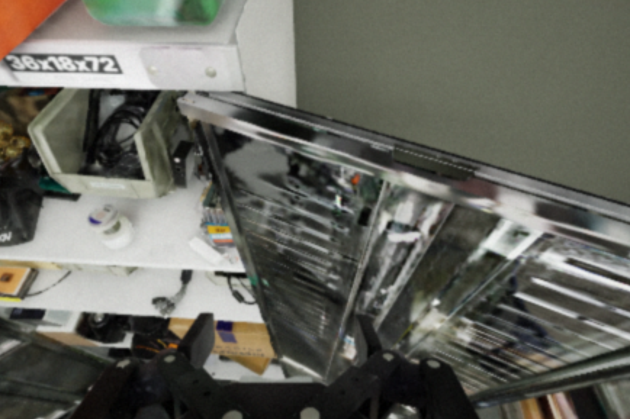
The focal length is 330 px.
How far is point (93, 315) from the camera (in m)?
1.14
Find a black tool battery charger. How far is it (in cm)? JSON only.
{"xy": [6, 222], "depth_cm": 63.2}
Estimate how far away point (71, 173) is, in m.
0.65
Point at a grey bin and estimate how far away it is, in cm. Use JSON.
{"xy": [60, 122], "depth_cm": 61.1}
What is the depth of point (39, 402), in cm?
133.9
